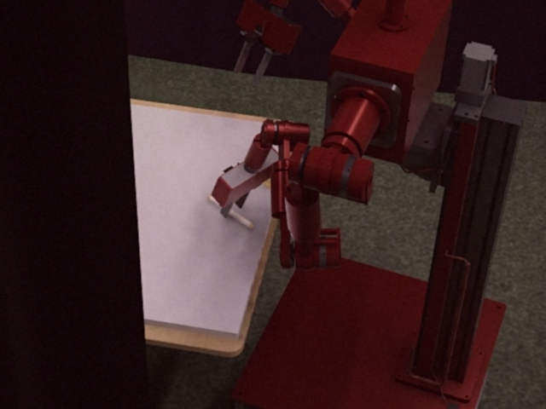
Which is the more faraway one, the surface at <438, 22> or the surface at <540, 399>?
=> the surface at <540, 399>
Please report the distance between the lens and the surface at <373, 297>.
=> about 10.1 feet
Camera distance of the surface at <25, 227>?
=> about 3.4 feet
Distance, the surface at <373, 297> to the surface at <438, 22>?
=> about 3.2 feet
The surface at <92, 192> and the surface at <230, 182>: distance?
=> about 5.0 feet
